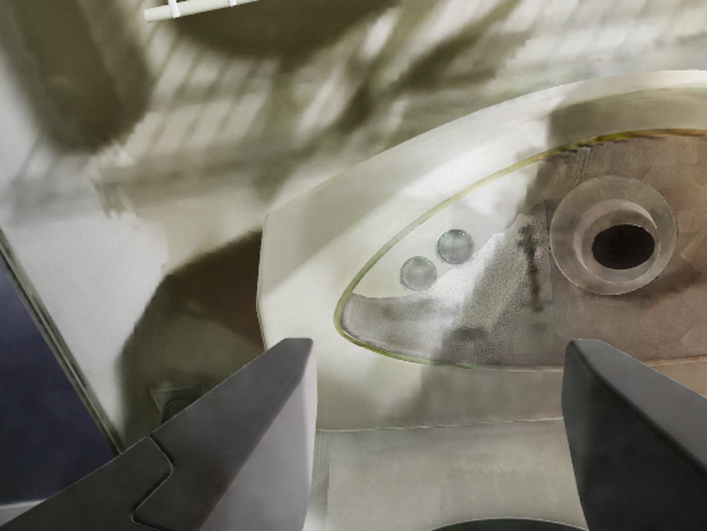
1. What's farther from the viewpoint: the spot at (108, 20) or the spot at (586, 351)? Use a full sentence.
Between the spot at (108, 20) and the spot at (586, 351), the more distant from the lens is the spot at (108, 20).
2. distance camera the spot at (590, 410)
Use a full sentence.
The camera sees the spot at (590, 410) at a depth of 9.5 cm.
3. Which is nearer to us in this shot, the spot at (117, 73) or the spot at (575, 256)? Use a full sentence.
Between the spot at (117, 73) and the spot at (575, 256), the one closer to the camera is the spot at (575, 256).
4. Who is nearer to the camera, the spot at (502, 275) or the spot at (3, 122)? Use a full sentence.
Comparing how far the spot at (502, 275) and the spot at (3, 122) are from the camera, the nearer is the spot at (502, 275).
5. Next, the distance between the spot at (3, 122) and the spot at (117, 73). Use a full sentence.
distance from the spot at (3, 122) to the spot at (117, 73) is roughly 12.6 cm
